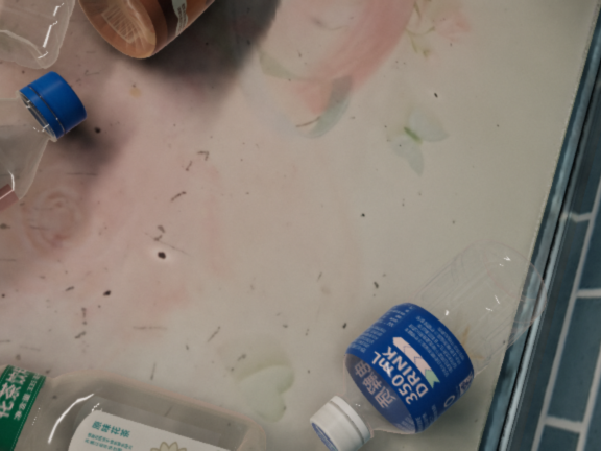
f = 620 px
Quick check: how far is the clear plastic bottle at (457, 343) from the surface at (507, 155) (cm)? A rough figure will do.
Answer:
17
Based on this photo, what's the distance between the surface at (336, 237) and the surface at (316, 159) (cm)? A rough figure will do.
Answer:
5
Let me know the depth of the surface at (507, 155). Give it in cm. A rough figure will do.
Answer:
45
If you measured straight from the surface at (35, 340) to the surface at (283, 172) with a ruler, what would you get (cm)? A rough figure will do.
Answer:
17
